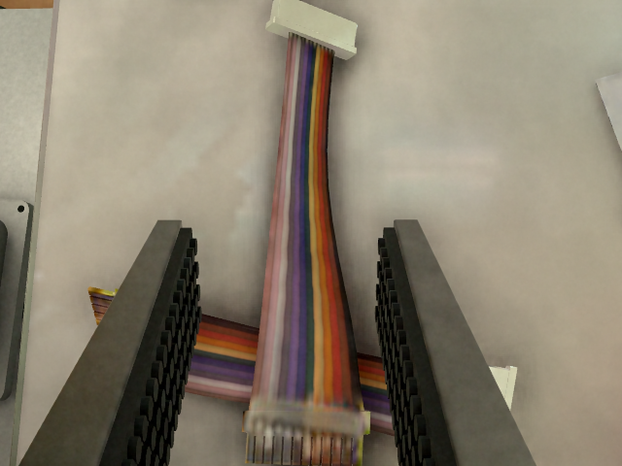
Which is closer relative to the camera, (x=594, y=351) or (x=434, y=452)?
(x=434, y=452)

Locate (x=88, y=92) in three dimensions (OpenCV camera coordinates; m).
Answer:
(-0.058, -0.036, 0.200)

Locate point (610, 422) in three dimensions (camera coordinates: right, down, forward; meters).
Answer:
(0.063, 0.040, 0.164)

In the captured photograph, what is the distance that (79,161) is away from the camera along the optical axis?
197mm

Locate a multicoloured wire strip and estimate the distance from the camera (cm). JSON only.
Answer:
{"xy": [310, 333], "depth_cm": 16.7}

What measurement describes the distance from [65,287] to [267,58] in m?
0.076

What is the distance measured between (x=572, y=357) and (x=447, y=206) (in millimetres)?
43

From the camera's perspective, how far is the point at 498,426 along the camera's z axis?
0.090m

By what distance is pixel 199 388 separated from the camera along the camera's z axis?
0.178m

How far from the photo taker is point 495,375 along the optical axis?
0.165m

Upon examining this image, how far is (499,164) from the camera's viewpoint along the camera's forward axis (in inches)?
7.02

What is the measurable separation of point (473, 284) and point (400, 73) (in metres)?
0.054

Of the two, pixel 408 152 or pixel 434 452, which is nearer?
pixel 434 452

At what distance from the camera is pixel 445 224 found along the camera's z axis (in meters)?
0.178

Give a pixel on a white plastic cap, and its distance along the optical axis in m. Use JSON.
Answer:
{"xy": [329, 33], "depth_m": 0.182}

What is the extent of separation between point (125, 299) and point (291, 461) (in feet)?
0.214

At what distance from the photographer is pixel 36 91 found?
71.3 centimetres

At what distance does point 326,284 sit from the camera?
0.171 meters

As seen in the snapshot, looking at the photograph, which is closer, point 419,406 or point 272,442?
point 419,406
